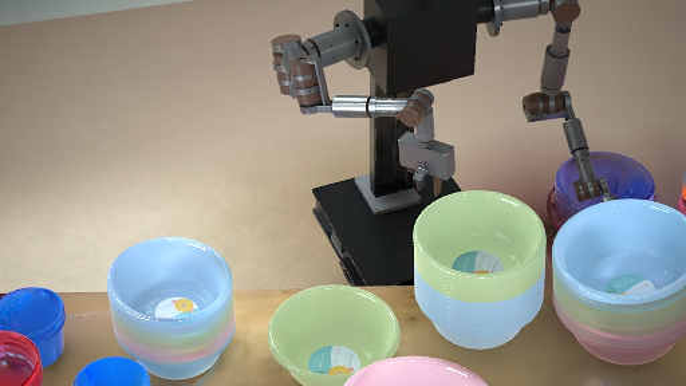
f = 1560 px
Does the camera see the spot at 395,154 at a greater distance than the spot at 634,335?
yes
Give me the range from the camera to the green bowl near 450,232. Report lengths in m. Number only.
4.25
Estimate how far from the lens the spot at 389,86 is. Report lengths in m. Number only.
4.56
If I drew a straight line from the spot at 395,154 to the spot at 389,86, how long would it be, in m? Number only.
0.58
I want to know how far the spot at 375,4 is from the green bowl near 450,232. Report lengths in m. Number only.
0.71
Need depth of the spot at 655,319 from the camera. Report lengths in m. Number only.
3.97
